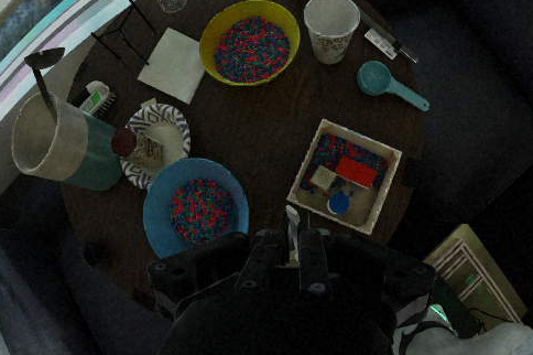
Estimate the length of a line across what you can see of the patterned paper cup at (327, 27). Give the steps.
Real size: about 8.4 cm
Endpoints: (302, 15), (351, 38)
Size in the image = sqrt((351 - 302)^2 + (38 - 15)^2) = 54 px
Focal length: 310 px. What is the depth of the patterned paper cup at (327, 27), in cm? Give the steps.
Distance = focal length * real size / size in the image = 310 * 8.4 / 54 = 48.2 cm
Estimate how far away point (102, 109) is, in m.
0.538
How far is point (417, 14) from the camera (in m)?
1.295
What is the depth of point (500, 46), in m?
1.162
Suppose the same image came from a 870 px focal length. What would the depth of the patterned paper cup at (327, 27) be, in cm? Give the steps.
Distance = focal length * real size / size in the image = 870 * 8.4 / 54 = 135.3 cm
